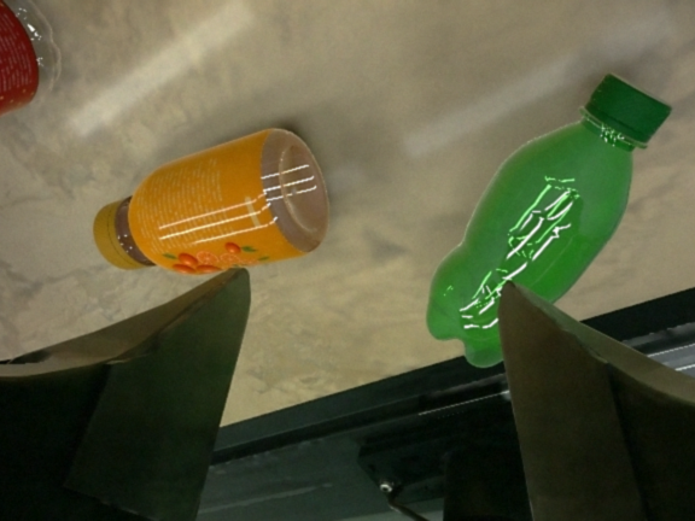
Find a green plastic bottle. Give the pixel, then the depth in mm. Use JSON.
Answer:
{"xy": [572, 200], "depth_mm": 183}

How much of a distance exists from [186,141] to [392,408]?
0.814ft

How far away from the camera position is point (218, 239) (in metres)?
0.224

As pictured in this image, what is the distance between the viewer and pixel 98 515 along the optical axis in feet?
0.262

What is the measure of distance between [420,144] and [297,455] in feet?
0.996

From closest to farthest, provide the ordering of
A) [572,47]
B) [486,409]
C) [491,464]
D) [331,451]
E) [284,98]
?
1. [572,47]
2. [284,98]
3. [491,464]
4. [486,409]
5. [331,451]

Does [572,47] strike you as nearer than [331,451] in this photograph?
Yes

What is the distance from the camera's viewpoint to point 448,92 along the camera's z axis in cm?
22.6

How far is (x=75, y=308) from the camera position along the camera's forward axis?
14.62 inches

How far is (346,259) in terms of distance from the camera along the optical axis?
0.967 ft

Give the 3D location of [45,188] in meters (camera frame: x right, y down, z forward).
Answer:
(-0.189, -0.045, 0.312)

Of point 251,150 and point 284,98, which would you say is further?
point 284,98

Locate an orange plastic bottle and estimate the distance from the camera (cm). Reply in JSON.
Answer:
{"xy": [188, 226], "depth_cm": 22.5}

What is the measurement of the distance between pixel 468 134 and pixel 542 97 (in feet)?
0.126

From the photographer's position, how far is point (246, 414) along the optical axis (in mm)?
406

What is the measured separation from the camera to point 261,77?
0.242m

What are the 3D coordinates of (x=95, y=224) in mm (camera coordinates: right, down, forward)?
(-133, -19, 262)

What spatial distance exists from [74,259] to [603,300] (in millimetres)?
352

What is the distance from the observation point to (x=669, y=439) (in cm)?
6.9
